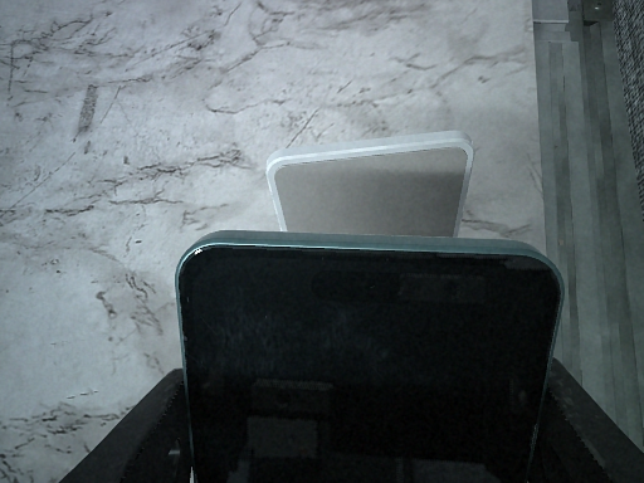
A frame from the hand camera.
Between the spot at column 258, row 184 and the spot at column 209, row 250, what's closest to the camera? Answer in a sentence. -> Between the spot at column 209, row 250 and the spot at column 258, row 184, the nearer to the camera turns out to be the spot at column 209, row 250.
How far is it from the spot at column 541, row 59 over to the spot at column 520, row 399? Reply in plain English. -> Straight-line distance, the spot at column 541, row 59 to the spot at column 520, row 399: 0.287 meters.
Tell me which of the spot at column 330, row 180 and the spot at column 541, row 59 is more distant from the lens. Answer in a sentence. -> Seen from the camera, of the spot at column 330, row 180 and the spot at column 541, row 59 the further one is the spot at column 541, row 59.
